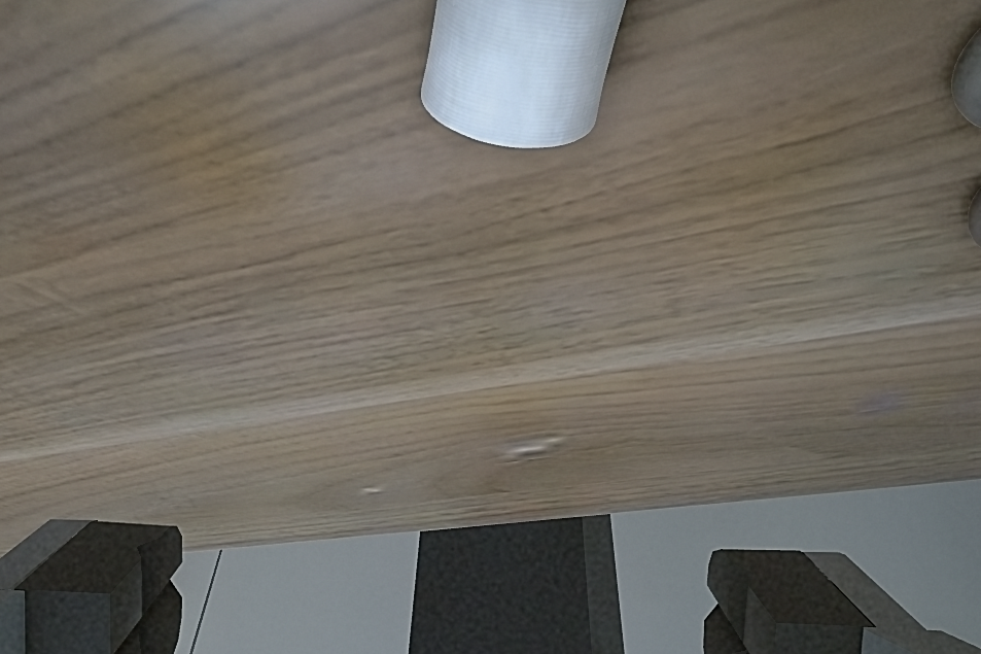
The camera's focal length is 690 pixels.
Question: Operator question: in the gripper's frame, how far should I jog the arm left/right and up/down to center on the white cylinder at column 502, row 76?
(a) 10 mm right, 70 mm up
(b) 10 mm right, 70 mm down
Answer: a

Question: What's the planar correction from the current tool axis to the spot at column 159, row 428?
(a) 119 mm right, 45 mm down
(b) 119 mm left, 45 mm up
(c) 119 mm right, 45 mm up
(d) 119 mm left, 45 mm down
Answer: d

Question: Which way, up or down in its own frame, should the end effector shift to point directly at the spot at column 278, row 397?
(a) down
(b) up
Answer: a

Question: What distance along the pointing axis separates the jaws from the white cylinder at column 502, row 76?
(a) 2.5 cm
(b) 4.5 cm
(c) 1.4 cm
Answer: b

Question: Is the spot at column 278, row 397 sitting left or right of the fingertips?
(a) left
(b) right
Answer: a

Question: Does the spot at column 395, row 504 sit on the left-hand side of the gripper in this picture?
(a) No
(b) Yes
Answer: b

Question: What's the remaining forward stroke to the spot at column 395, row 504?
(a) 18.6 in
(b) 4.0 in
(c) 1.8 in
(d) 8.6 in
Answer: d

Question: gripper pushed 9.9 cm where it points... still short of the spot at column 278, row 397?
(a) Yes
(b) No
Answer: a

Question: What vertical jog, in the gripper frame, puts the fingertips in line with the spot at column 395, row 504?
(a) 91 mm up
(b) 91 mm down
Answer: b

